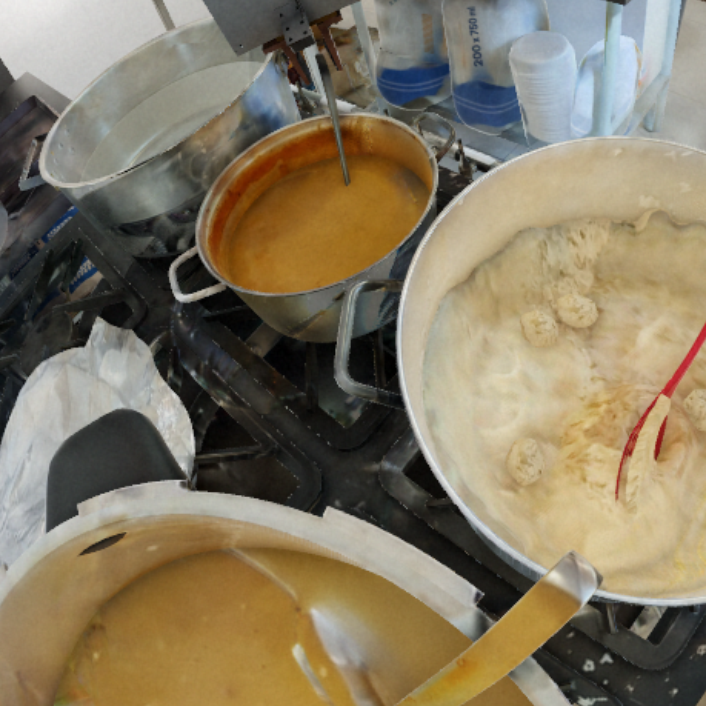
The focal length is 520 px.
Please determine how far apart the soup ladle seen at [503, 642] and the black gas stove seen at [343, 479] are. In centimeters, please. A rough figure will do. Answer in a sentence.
My estimate is 36 cm.
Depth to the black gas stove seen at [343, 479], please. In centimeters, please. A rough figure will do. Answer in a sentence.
I'd say 50 cm.
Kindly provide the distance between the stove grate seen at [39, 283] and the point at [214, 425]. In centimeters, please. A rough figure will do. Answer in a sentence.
I get 40 cm.
